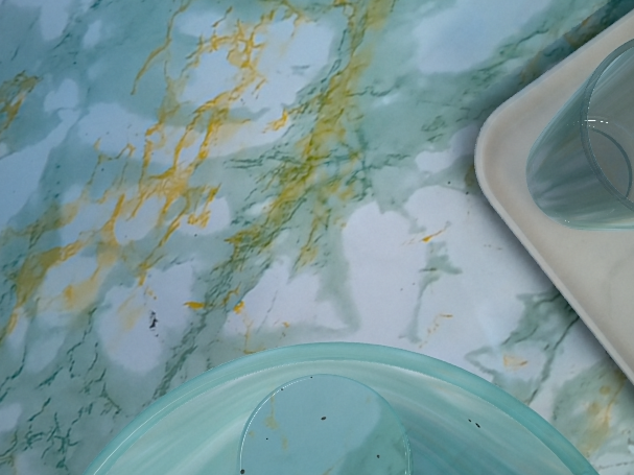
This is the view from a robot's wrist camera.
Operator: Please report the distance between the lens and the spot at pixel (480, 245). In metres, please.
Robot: 0.287 metres
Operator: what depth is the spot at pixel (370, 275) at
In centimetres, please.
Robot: 28.3 centimetres
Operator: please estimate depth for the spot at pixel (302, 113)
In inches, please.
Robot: 11.5 inches
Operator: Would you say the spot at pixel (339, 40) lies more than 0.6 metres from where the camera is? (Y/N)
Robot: N
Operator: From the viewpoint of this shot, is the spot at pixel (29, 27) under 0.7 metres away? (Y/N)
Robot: Y
